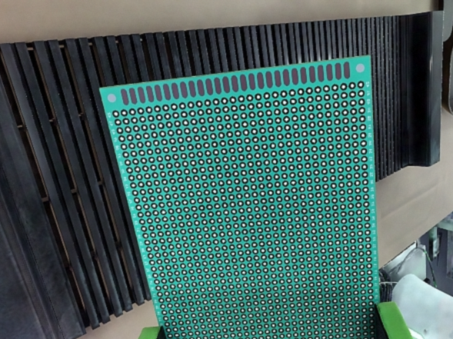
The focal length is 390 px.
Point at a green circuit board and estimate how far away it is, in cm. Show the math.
Pixel: (275, 281)
Edge pixels: (132, 221), (375, 212)
Span in pixels = √((375 - 132)² + (221 - 212)²) = 243 px
Real span ≈ 8.0 cm
Distance from the camera = focal length × real span / span in pixels = 390 × 8.0 / 243 = 12.8 cm
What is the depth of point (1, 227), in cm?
19.0
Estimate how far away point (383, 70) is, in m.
0.423
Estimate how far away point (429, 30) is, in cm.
42.9
